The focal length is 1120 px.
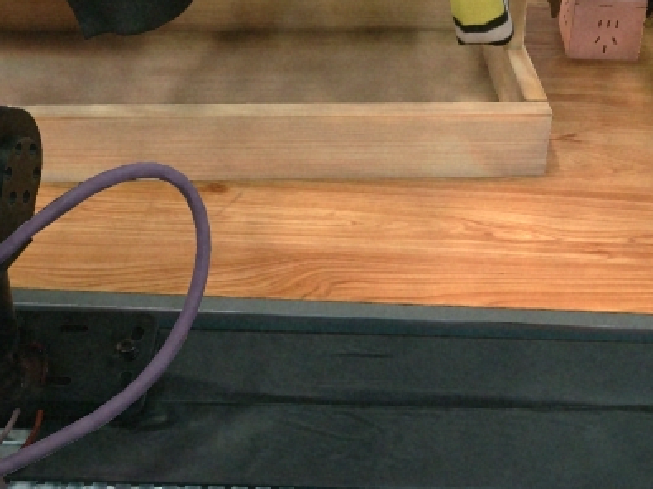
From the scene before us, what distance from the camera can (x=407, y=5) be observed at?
0.937m

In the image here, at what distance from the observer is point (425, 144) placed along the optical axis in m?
0.760

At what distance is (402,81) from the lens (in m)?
0.874

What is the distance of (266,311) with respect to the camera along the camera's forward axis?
675 millimetres

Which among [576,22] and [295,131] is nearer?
[295,131]

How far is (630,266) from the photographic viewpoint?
69.7cm

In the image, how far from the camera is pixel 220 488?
0.545m

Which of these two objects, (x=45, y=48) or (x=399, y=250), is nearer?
(x=399, y=250)

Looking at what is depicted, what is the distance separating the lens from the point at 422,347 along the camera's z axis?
0.629 metres

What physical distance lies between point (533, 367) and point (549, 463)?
73mm

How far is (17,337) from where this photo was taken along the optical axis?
0.593 meters

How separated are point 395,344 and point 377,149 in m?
0.177

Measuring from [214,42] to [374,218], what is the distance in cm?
27.3

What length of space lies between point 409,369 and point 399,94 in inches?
11.92

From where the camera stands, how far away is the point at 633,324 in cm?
66.5

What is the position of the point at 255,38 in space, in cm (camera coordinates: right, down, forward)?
(-5.9, -17.2, 93.3)

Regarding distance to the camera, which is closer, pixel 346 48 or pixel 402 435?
pixel 402 435

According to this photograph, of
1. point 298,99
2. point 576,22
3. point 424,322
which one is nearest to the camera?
point 424,322

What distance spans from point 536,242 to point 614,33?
0.919 ft

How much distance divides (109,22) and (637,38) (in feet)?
1.438

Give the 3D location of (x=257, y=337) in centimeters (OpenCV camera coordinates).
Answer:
(-3.9, 5.2, 63.5)

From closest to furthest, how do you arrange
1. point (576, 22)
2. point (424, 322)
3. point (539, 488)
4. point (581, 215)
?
point (539, 488)
point (424, 322)
point (581, 215)
point (576, 22)

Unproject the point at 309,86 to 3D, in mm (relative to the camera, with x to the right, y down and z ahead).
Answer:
(-13, -122, 865)
